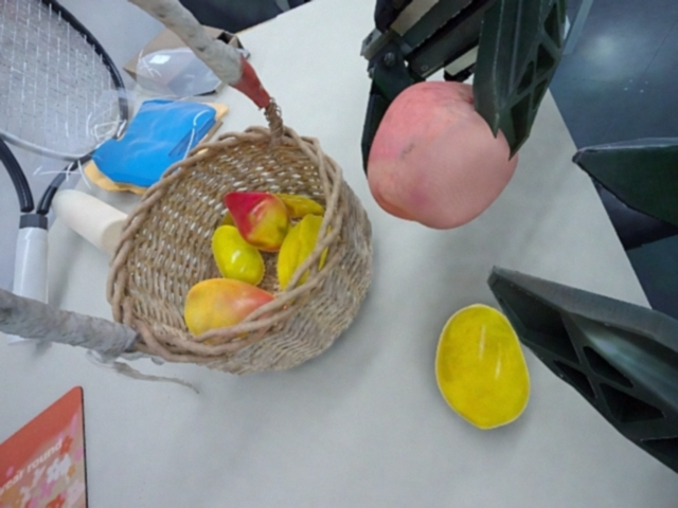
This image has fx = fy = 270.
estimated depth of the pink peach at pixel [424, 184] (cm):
9.0
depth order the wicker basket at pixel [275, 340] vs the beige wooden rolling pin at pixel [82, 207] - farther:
beige wooden rolling pin
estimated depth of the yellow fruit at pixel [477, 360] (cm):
15.6
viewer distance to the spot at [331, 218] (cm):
17.2
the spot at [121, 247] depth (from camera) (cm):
22.2
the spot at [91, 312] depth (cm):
36.2
